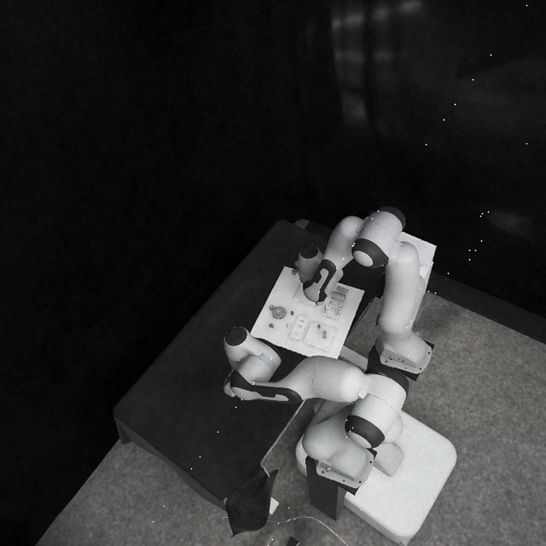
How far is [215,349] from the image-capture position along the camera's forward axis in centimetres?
221.1

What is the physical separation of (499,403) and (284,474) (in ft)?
3.915

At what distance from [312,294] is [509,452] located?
1493 millimetres

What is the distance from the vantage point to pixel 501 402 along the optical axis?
2.774 m

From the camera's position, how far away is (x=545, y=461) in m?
2.587

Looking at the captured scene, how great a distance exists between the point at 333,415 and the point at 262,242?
114.8 cm

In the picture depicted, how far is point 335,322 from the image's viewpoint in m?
2.227

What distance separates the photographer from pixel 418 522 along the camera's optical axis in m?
2.276

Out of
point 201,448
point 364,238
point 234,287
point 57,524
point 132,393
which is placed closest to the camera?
point 364,238

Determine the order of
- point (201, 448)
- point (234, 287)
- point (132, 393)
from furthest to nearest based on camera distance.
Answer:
point (234, 287) > point (132, 393) > point (201, 448)

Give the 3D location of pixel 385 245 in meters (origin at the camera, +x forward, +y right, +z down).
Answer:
(1.595, 0.341, -0.084)

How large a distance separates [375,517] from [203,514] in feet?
2.783

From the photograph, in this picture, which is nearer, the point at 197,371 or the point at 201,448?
the point at 201,448

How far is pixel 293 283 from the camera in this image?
7.742 ft

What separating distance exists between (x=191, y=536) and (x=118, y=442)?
25.19 inches

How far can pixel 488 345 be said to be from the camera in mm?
2966

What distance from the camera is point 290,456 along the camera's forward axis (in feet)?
8.872

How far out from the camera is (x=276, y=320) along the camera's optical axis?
2.258m

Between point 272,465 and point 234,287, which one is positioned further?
point 272,465

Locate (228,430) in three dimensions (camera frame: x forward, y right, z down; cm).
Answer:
(200.6, -17.1, 60.2)

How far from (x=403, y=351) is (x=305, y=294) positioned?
0.441 m

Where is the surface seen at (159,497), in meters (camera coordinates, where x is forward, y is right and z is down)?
(2.643, -0.574, 1.134)

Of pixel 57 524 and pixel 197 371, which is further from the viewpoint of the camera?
pixel 57 524
